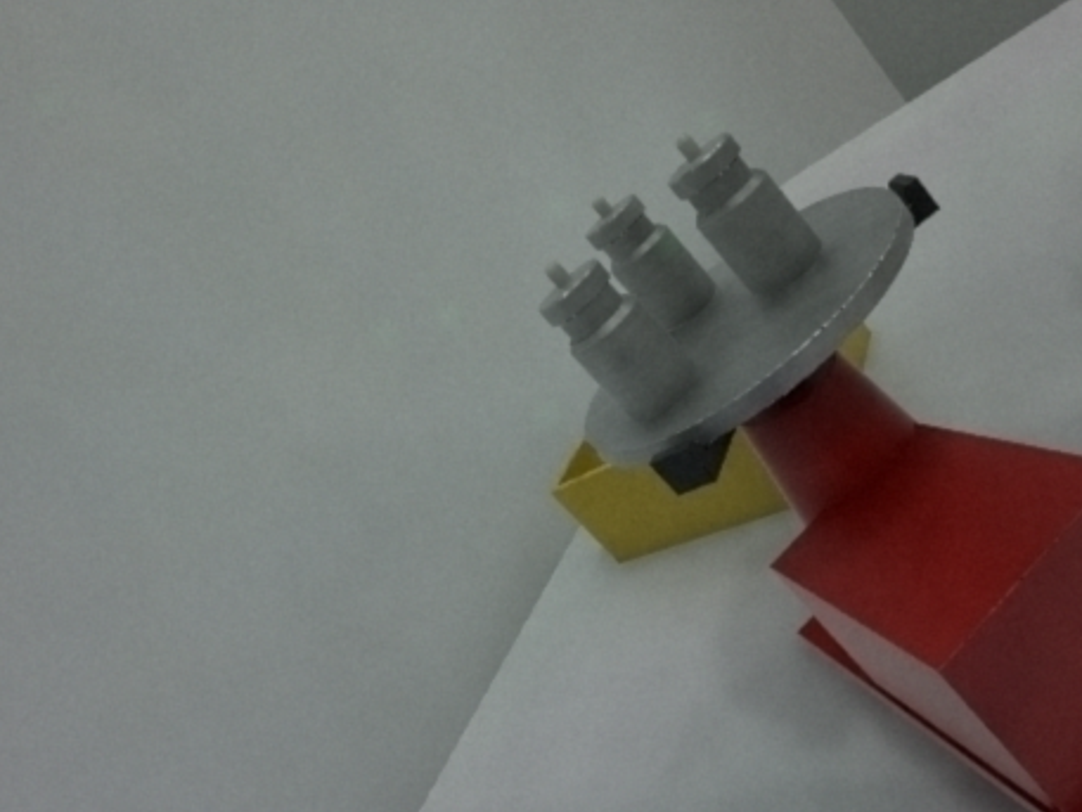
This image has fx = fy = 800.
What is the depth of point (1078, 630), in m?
0.161
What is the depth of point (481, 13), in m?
0.616
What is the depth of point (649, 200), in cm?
66.6
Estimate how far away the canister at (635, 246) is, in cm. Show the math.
True size ≈ 4.6 cm
Edge pixels: (592, 203), (700, 312)
Size in pixels = √((700 − 592)² + (312 − 203)²) = 153 px
Distance = focal length × true size ÷ size in pixels = 800 × 4.6 ÷ 153 = 24.1 cm
